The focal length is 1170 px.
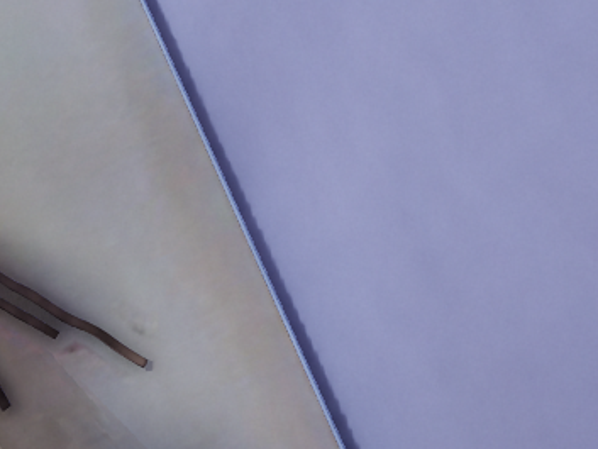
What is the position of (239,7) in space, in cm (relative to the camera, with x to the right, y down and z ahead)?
(-3.2, -11.7, 63.4)

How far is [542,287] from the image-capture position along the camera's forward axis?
0.44 m

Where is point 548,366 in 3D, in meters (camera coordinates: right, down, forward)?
(0.097, 0.056, 0.458)

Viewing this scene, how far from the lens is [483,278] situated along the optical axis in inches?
19.00

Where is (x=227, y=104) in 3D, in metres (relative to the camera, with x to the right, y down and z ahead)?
(-0.042, -0.071, 0.696)

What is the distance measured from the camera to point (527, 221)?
44.0 cm

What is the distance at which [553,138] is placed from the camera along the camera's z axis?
41.0 cm

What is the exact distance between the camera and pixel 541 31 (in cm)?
39.8

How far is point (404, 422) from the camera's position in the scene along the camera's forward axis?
0.60 meters

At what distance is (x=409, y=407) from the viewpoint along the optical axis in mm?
589

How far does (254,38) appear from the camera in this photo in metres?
0.63

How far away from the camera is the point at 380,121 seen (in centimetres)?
52.4
